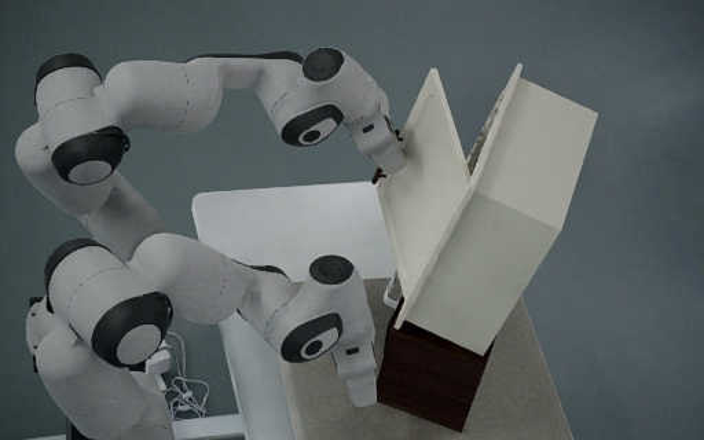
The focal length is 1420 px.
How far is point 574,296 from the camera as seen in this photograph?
13.716 ft

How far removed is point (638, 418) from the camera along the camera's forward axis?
3.901m

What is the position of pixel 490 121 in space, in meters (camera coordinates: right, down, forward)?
(0.248, -0.176, 2.540)

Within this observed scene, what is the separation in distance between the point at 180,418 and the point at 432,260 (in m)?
1.482

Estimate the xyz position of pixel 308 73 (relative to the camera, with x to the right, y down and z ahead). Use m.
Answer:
(-0.071, -0.241, 2.334)

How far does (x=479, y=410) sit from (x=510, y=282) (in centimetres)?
41.7

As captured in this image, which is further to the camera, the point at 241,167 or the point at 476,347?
the point at 241,167

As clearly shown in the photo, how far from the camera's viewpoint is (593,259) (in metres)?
4.299

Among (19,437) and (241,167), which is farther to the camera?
(241,167)

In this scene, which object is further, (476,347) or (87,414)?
(476,347)

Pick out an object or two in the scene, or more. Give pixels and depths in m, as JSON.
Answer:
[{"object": "cream cupboard", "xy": [486, 215], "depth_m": 2.290}]

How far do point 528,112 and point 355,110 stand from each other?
0.976 ft

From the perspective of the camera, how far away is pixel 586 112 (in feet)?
8.104

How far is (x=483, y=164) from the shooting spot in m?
2.275

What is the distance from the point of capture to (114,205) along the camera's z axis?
2456mm

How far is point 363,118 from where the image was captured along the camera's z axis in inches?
95.35

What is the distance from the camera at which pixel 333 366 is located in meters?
2.718

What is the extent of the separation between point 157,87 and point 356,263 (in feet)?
3.005
